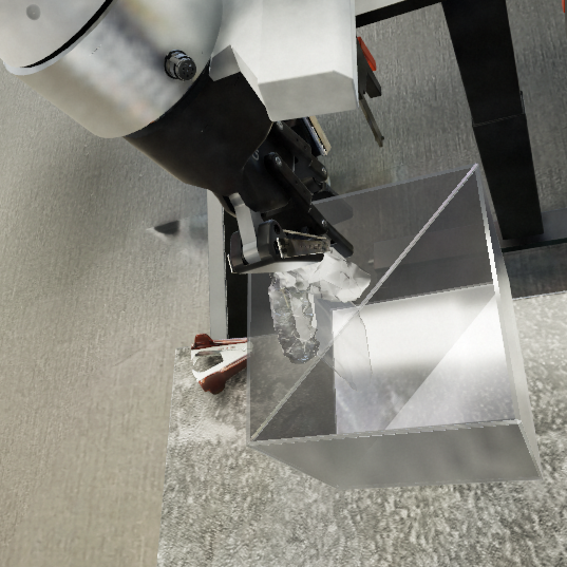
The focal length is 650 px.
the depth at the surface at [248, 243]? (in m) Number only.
0.34

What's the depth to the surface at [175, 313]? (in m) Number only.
1.73

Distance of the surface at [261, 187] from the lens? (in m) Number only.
0.34

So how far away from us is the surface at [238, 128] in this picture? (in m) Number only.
0.31

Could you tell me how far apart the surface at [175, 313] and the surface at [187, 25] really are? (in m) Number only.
1.50

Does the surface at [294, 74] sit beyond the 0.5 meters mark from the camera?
No

